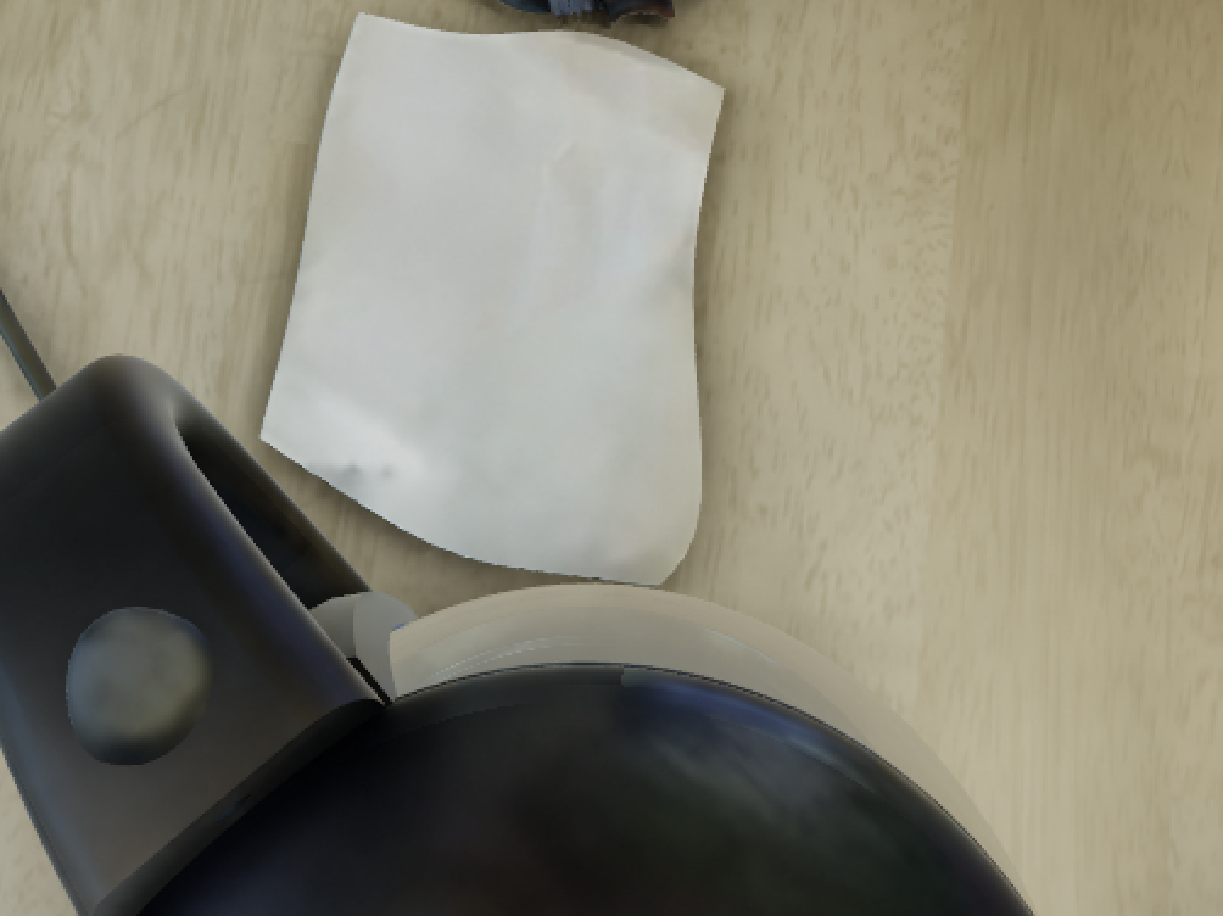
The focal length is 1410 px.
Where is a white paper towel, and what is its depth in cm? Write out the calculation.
Pixel: (544, 381)
Endpoints: (463, 555), (568, 31)
Size in the image = sqrt((568 - 463)^2 + (555 - 31)^2) = 534 px
Actual size: about 14.6 cm
Depth = focal length * actual size / size in the image = 1410 * 14.6 / 534 = 38.6 cm
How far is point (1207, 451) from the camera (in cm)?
36.8
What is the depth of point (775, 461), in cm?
36.9
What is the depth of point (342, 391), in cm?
35.2
